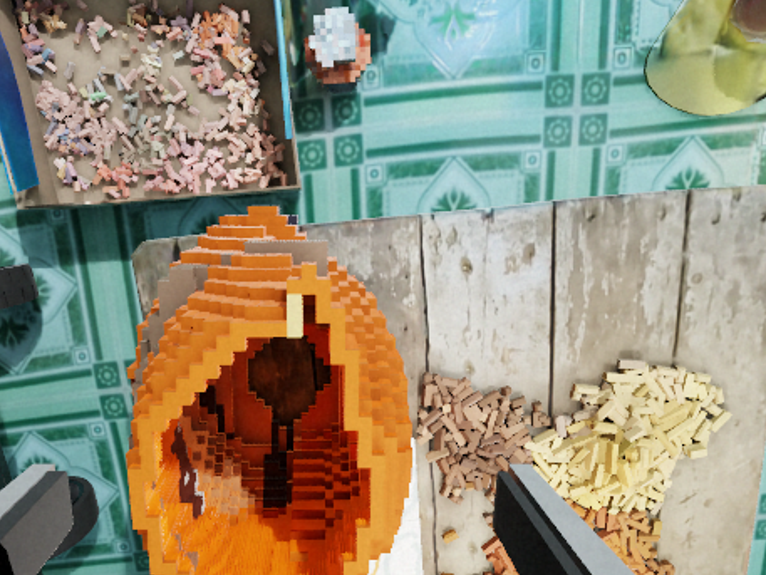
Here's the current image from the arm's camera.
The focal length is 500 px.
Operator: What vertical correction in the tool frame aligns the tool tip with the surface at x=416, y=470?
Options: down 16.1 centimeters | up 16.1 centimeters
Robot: down 16.1 centimeters
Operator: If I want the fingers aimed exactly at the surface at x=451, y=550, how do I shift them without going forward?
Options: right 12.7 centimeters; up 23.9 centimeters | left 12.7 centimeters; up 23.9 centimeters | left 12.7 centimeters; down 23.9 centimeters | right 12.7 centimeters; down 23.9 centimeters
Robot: right 12.7 centimeters; down 23.9 centimeters
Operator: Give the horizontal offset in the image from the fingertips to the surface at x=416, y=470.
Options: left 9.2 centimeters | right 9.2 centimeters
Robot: right 9.2 centimeters
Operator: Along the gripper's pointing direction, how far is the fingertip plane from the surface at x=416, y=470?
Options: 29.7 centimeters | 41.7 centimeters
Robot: 29.7 centimeters
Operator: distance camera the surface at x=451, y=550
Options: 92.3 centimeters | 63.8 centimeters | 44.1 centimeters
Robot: 44.1 centimeters
